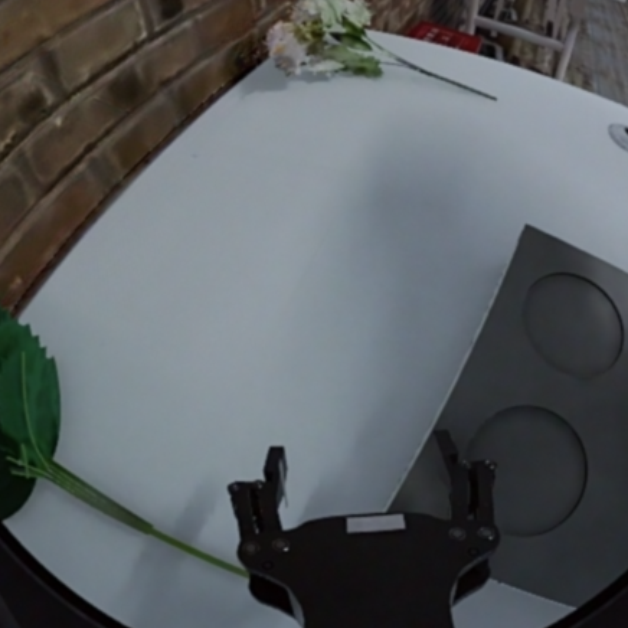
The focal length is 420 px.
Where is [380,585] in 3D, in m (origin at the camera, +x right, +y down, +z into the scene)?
(0.018, 0.086, 0.112)

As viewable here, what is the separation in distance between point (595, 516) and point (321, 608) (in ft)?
0.591

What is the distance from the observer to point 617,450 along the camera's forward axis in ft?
0.667

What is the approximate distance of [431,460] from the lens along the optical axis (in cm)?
21.8

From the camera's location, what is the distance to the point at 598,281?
0.849 feet

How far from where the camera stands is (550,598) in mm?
170

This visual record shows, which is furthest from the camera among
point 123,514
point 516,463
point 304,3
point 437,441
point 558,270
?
point 304,3

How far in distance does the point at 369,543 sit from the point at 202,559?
0.528 feet

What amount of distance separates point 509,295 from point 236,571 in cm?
25.3

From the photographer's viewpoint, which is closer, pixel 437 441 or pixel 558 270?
pixel 437 441

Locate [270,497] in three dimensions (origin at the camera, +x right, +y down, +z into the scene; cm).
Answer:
(-1.9, 7.7, 16.5)

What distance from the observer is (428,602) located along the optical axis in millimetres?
104

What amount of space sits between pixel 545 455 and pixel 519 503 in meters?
0.033

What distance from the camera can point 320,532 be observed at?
0.137m

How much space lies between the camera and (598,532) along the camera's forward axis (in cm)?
18.3

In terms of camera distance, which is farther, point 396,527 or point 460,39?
point 460,39

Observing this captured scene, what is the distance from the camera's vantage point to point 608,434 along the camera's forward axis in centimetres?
20.9

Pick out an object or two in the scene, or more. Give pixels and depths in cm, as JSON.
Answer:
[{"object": "green artificial leaf sprig", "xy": [0, 399], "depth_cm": 22.7}]
